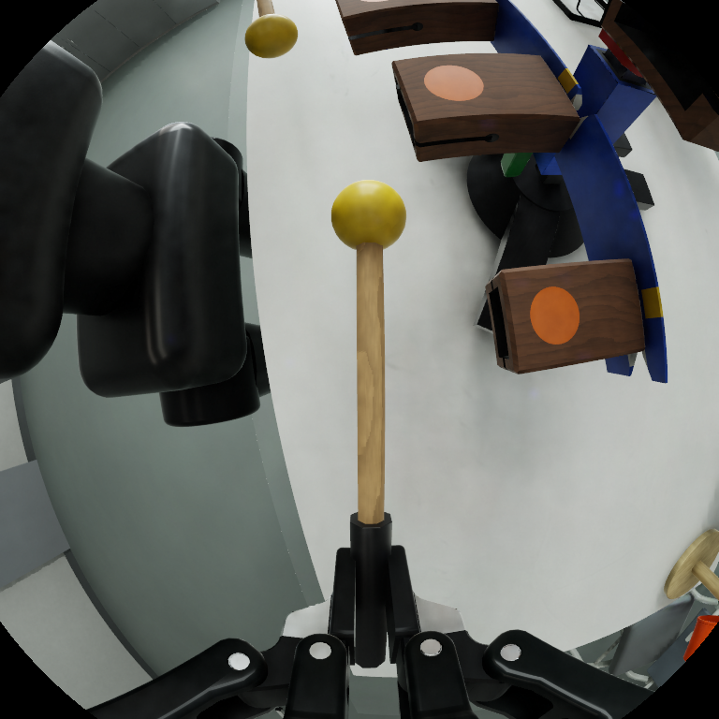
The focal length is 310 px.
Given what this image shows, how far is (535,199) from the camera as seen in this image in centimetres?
16.8

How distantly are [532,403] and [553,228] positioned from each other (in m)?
0.131

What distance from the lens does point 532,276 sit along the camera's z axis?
90 millimetres

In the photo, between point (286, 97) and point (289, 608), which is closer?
point (286, 97)

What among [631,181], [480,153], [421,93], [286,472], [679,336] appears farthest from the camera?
[286,472]

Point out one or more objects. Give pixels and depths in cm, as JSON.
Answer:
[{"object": "mallet", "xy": [380, 226], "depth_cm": 8.1}, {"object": "long bar", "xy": [606, 190], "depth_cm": 8.3}, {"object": "smallest block", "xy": [589, 318], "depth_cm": 8.6}]

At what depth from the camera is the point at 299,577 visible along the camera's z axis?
1110 millimetres

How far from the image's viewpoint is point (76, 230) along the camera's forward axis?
121 millimetres

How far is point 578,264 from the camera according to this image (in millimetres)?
86

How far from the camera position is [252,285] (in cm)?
105.0

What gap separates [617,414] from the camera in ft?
0.642

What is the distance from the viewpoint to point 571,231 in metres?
0.178

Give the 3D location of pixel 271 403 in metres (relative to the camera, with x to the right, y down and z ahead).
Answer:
(-0.319, 0.160, 1.065)

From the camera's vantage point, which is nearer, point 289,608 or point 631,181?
point 631,181

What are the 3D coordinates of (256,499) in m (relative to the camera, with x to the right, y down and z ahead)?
(-0.421, 0.570, 1.111)

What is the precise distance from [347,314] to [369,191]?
0.155 meters

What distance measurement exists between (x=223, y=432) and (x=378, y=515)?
1.193m

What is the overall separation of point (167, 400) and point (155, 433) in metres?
1.223
